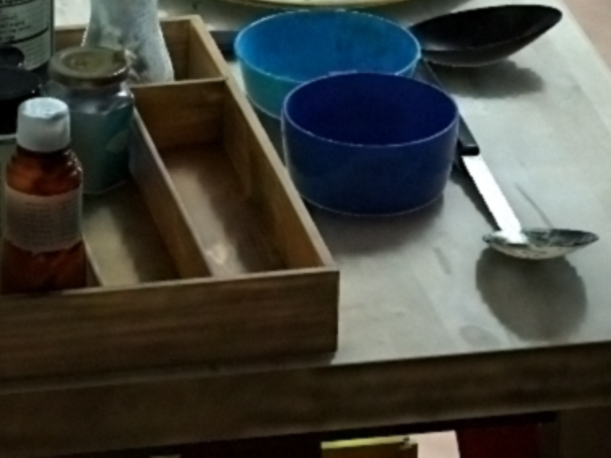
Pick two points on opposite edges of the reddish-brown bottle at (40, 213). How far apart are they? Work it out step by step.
Real size ≈ 8.2 cm
Endpoints: (39, 151), (43, 291)
Size in pixels = √((43 − 39)² + (291 − 151)²) = 140 px
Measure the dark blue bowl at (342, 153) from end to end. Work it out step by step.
Real size ≈ 10.4 cm
Endpoints: (282, 136), (454, 151)
Size in pixels = √((454 − 282)² + (151 − 136)²) = 173 px
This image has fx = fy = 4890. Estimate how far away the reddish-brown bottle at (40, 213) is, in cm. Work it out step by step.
Depth = focal length × real size / size in pixels = 4890 × 8.2 / 140 = 286.4 cm
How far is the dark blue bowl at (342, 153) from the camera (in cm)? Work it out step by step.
Depth = focal length × real size / size in pixels = 4890 × 10.4 / 173 = 294.0 cm
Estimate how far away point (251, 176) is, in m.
2.936
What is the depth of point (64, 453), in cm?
275.7
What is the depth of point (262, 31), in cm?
309.8
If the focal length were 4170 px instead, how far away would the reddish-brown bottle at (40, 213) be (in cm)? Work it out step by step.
Depth = focal length × real size / size in pixels = 4170 × 8.2 / 140 = 244.2 cm
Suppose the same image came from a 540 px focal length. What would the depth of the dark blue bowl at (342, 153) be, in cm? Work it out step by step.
Depth = focal length × real size / size in pixels = 540 × 10.4 / 173 = 32.5 cm
